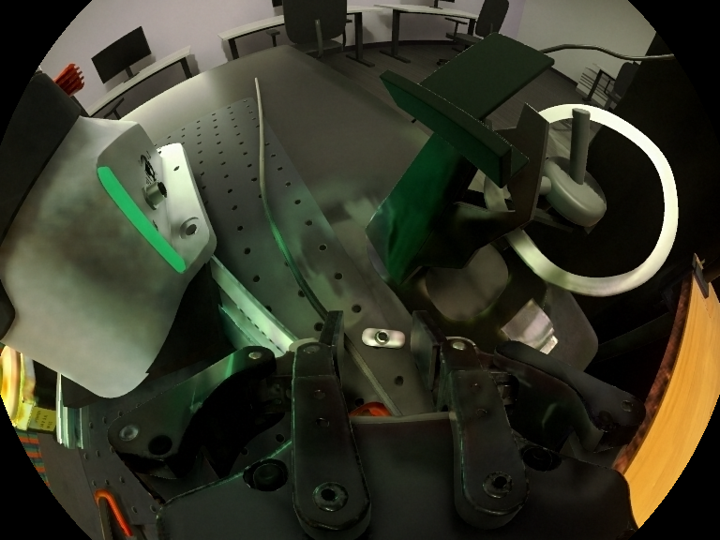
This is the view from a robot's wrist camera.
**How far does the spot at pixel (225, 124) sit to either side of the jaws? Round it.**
7 in to the left

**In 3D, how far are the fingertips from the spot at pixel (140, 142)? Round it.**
8 in

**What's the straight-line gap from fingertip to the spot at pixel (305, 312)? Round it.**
2 in

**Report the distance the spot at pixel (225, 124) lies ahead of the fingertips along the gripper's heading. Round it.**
7 in

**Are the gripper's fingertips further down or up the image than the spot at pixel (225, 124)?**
down

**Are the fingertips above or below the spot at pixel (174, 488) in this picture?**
above

